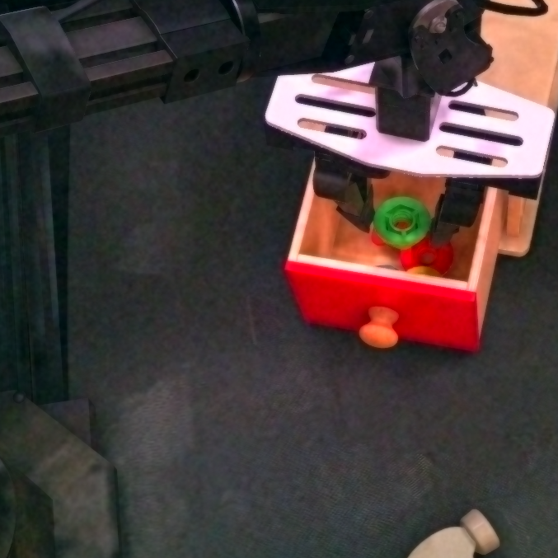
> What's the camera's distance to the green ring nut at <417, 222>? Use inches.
33 inches, roughly.
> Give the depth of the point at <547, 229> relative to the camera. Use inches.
Somewhere near 36 inches.
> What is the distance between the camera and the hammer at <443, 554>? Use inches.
The hammer at <443, 554> sits about 32 inches away.
